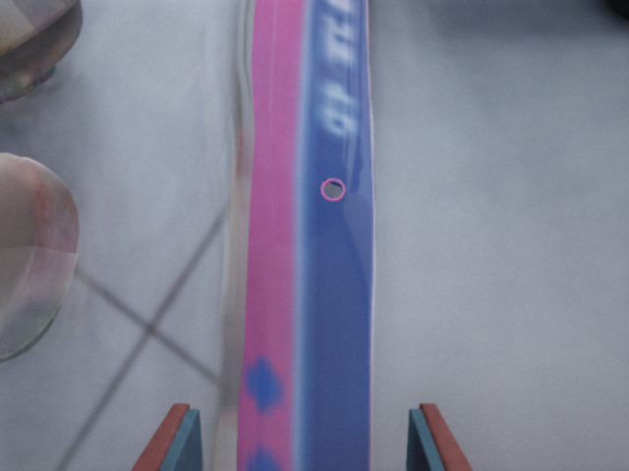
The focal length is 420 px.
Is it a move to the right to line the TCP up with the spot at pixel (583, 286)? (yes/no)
Yes

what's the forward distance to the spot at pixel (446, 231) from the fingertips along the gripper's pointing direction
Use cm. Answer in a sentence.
The forward distance from the fingertips along the gripper's pointing direction to the spot at pixel (446, 231) is 5.6 cm.

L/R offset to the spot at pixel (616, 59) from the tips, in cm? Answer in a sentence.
The off-center distance of the spot at pixel (616, 59) from the gripper centerline is 11.2 cm right.

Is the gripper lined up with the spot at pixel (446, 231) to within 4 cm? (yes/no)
No

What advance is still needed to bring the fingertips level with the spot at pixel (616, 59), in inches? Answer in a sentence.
In the pointing direction, the distance still to close between the jaws and the spot at pixel (616, 59) is 2.4 in.

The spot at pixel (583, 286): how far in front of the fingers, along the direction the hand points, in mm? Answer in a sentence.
Moving straight along its axis, the tool tip reaches the level of the spot at pixel (583, 286) after 43 mm.

